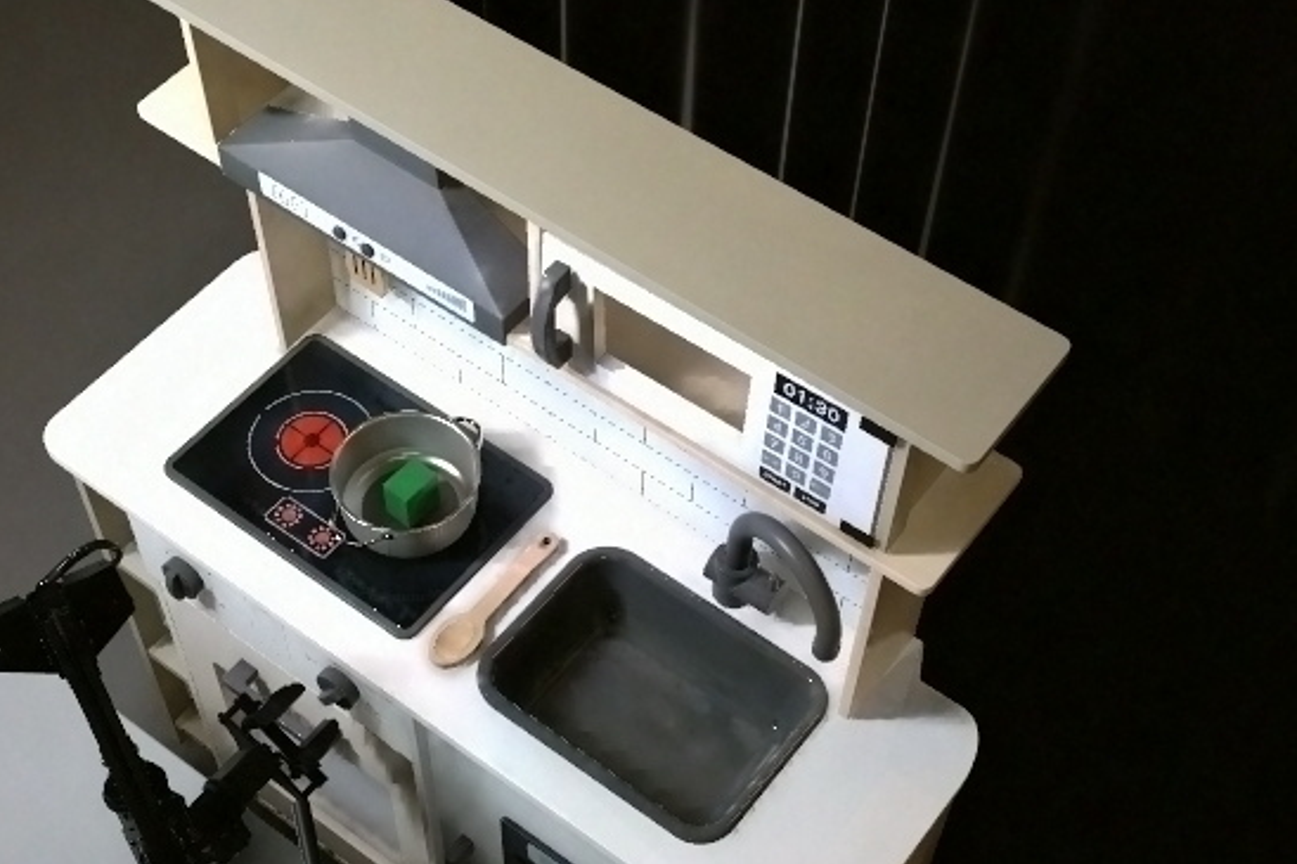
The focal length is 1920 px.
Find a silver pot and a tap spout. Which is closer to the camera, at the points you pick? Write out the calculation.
Silver pot: pixel (377, 460), depth ≈ 160.0 cm
Tap spout: pixel (820, 595), depth ≈ 139.8 cm
Compare the depths: 139.8 < 160.0
Answer: tap spout
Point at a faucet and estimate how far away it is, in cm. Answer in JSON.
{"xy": [746, 585], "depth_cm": 150.5}
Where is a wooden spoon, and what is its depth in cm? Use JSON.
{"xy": [455, 640], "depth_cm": 151.2}
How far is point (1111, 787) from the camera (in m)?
2.067
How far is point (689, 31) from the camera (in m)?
2.311
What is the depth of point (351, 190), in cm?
137.5
